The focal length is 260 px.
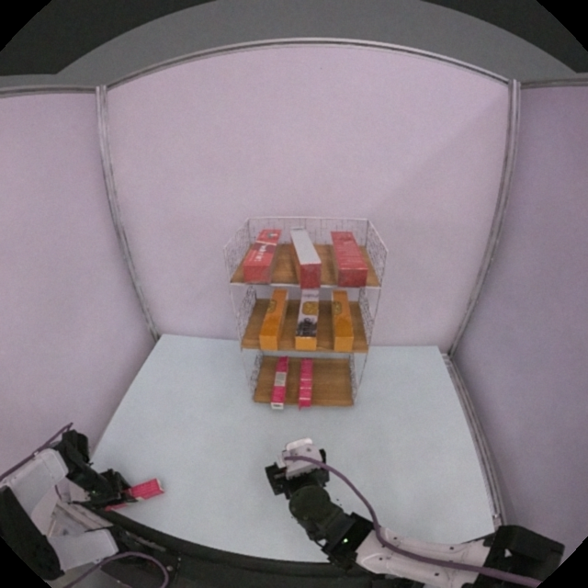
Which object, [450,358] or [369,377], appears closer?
[369,377]

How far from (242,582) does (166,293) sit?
2.988ft

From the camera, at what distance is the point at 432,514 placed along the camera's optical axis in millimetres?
404

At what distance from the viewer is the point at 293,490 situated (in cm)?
35.4

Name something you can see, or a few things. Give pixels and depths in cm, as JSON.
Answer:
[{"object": "orange toothpaste box", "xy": [271, 324], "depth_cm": 58.3}, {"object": "red toothpaste box", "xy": [344, 254], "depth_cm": 50.1}, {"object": "pink toothpaste box", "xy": [155, 489], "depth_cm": 45.0}]

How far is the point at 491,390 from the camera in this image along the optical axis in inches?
24.41

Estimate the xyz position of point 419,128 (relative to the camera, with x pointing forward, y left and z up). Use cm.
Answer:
(52.4, -32.0, 42.4)

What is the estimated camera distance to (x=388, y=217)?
26.30 inches

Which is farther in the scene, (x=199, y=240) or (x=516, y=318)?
(x=199, y=240)

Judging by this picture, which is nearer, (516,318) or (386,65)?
(386,65)

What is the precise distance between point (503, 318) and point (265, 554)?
0.874 m

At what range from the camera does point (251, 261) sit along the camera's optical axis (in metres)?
0.484

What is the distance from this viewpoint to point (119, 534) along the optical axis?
26.8 centimetres

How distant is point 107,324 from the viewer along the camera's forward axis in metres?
0.713

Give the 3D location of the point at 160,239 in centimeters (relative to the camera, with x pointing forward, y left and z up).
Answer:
(76.4, 43.4, 17.7)

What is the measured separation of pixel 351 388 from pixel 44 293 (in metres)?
0.919

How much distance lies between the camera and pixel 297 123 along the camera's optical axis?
55.8 centimetres

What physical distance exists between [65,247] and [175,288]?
417 mm
